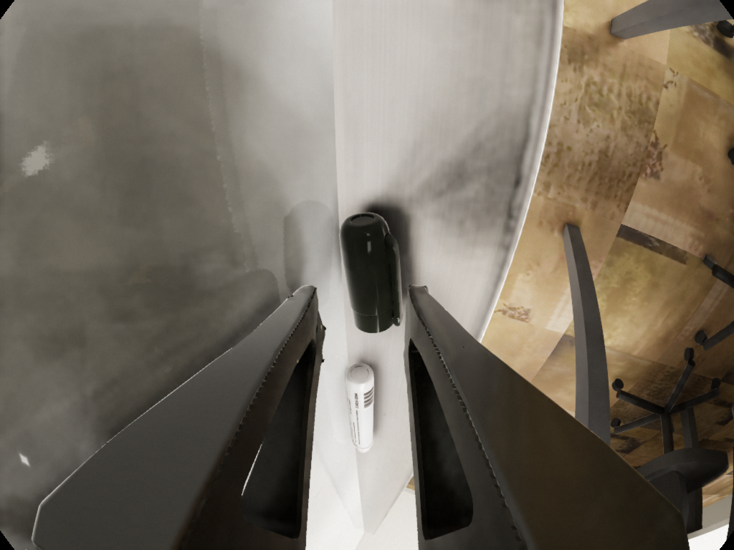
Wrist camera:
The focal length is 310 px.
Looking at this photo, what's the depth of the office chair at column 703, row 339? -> 64.6 centimetres
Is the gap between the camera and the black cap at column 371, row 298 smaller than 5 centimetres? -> Nope
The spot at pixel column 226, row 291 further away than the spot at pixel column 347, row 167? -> Nope
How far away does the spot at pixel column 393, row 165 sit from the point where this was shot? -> 8.5 centimetres
